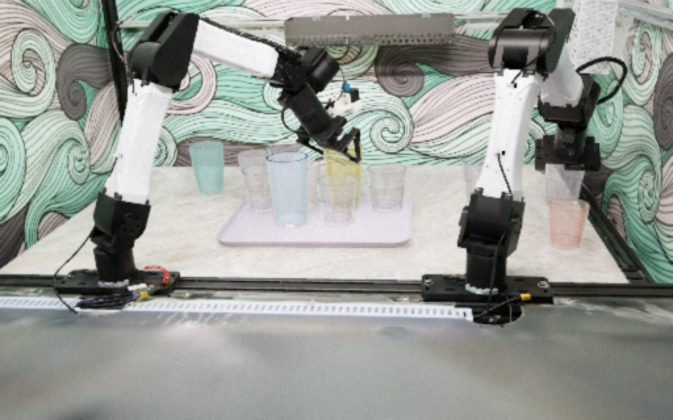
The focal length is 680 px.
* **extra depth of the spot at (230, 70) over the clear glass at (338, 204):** 1.5 feet
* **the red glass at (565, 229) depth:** 4.0 feet
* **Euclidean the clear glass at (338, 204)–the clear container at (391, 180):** 0.4 feet
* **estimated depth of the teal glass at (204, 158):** 5.2 feet
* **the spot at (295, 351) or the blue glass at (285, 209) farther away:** the blue glass at (285, 209)
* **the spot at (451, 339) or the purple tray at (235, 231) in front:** the spot at (451, 339)
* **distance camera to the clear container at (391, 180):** 4.6 feet
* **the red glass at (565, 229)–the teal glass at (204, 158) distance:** 2.7 feet
